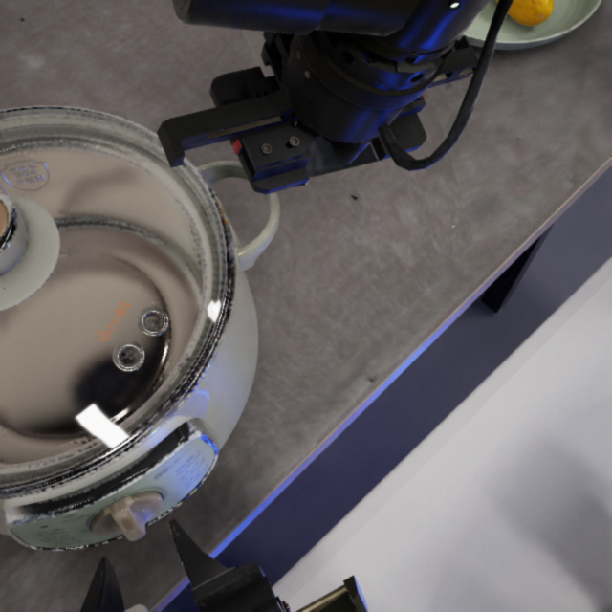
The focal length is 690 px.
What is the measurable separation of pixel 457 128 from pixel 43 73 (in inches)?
18.73

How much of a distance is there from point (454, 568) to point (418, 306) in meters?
0.19

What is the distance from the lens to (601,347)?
1.624 ft

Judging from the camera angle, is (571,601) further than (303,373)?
No

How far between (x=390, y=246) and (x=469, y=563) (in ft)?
0.78

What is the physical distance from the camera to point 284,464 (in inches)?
18.40

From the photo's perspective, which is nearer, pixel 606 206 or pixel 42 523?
pixel 42 523

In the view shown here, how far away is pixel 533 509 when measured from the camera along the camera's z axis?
1.462ft

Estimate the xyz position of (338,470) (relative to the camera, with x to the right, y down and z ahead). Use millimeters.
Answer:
(58, 291, 1214)

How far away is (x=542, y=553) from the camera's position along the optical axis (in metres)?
0.43

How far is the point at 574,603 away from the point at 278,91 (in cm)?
34.7

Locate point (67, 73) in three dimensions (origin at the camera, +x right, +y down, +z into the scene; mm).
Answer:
(-215, -210, 620)

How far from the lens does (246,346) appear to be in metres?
0.42

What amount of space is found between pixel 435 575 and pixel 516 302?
99.8 centimetres

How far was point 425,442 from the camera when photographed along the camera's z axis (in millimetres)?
470

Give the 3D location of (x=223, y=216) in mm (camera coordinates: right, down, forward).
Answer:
(-47, -50, 388)

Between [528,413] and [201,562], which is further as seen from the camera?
[528,413]

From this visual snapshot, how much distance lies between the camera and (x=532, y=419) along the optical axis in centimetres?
47.3

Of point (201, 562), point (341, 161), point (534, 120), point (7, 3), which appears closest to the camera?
point (201, 562)

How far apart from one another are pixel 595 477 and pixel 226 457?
24.6 cm

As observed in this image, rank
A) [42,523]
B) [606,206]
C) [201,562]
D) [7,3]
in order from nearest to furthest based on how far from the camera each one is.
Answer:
[201,562] → [42,523] → [7,3] → [606,206]

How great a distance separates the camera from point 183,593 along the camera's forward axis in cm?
113.0

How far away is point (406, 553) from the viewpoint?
43.6 cm
